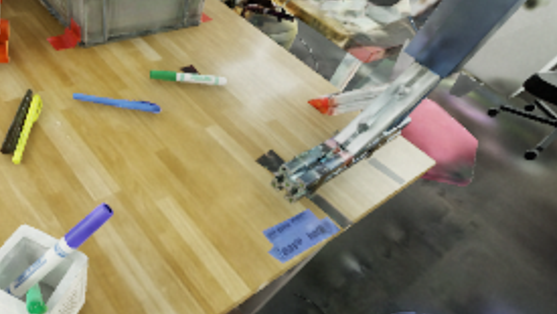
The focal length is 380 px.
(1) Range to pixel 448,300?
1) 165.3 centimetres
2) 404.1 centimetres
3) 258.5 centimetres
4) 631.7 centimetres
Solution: 1
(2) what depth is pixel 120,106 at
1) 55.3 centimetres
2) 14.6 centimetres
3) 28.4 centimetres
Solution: 1
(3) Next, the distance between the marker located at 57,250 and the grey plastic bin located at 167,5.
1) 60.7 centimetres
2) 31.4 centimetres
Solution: 1
